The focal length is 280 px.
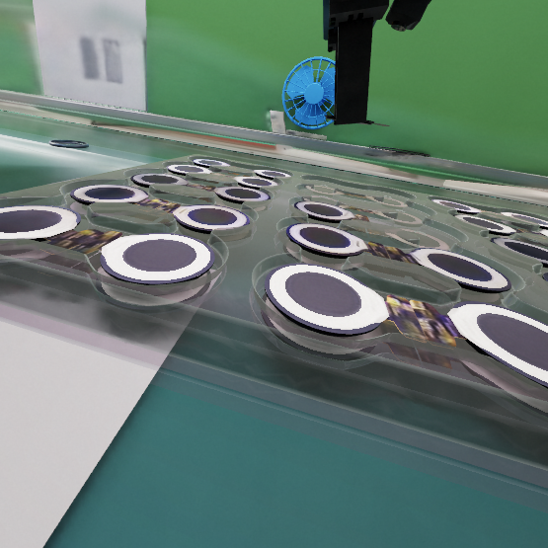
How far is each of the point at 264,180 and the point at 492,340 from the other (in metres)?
0.218

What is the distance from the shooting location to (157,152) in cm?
51.0

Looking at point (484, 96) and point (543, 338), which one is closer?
point (543, 338)

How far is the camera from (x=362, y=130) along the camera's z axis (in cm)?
63.1

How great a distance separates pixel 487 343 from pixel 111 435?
0.368 feet

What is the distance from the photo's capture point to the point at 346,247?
15.0 cm

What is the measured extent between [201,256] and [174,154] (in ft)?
1.629

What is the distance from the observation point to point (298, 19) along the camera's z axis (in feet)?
1.780

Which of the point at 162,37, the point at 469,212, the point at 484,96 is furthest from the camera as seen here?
the point at 162,37

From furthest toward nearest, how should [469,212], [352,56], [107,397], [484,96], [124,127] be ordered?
[124,127] → [484,96] → [469,212] → [352,56] → [107,397]

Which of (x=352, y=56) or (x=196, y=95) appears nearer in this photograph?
(x=352, y=56)

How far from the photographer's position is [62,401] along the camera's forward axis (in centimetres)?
7.6

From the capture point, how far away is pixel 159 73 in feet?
2.106

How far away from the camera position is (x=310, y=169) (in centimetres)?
60.5

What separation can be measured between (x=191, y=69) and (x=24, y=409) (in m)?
0.797

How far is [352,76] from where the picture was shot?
0.202 m

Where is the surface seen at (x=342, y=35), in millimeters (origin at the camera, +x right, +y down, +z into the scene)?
(49, -178, 188)

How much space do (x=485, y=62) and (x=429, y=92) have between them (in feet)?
0.339

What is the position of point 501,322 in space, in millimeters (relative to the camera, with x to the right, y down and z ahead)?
(81, 15, 112)

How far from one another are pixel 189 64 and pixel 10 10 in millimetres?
557

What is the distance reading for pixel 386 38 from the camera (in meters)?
0.537

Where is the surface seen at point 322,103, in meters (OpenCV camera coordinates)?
(0.104, -0.389, 0.588)

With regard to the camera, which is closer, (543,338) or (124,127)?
(543,338)
